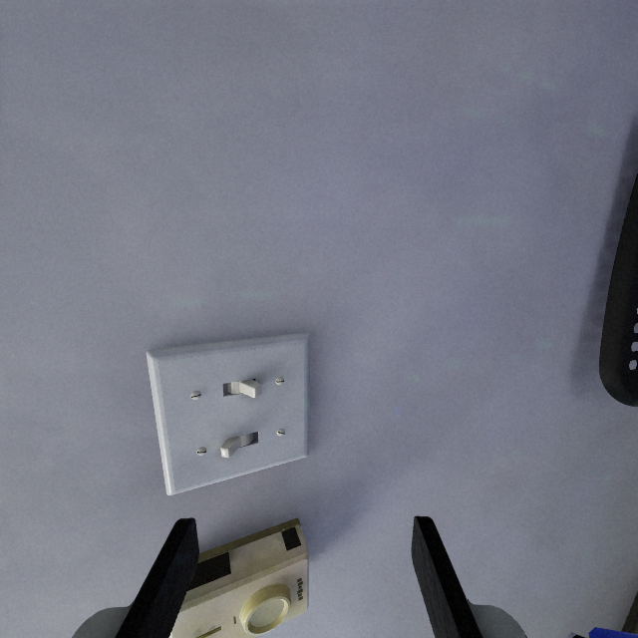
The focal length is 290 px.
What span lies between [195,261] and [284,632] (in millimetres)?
390

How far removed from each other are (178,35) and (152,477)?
0.278 m

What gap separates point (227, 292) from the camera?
0.200 meters

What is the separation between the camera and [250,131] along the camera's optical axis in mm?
182

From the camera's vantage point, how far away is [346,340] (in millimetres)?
247

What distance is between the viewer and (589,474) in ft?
1.704

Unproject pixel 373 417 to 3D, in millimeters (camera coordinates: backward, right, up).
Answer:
(-281, 53, -95)

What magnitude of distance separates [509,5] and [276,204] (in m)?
0.253

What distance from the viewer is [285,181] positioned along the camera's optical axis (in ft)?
0.646

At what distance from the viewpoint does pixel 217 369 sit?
20.4cm

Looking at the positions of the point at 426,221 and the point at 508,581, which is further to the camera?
the point at 508,581

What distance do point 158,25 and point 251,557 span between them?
36.5cm

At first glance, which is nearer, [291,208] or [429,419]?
[291,208]

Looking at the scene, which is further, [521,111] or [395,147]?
[521,111]

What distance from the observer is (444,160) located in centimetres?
24.2

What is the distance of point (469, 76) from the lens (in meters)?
0.232

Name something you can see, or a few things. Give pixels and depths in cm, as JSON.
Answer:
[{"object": "light switch plate", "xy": [207, 423], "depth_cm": 21.1}, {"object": "light switch toggle", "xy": [254, 387], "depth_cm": 20.6}]

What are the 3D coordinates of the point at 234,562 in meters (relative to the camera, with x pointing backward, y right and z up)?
(-0.236, -0.069, -0.199)
